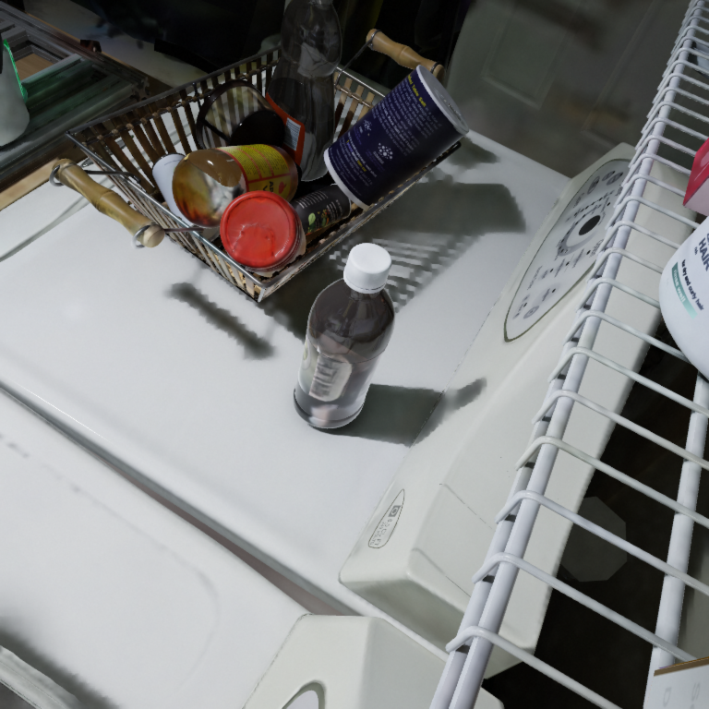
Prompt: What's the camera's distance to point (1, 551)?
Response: 46.0 centimetres

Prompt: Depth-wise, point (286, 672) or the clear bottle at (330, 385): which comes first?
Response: point (286, 672)

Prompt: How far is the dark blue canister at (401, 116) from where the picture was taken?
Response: 66.0 centimetres

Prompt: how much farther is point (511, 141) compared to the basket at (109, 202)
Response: 165.3 centimetres

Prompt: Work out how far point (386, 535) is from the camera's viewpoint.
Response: 49.3 centimetres

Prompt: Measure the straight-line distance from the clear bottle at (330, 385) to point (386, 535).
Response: 12.4 centimetres

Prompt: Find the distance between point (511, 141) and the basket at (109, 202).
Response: 189.1 centimetres

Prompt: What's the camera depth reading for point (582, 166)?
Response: 207.3 centimetres

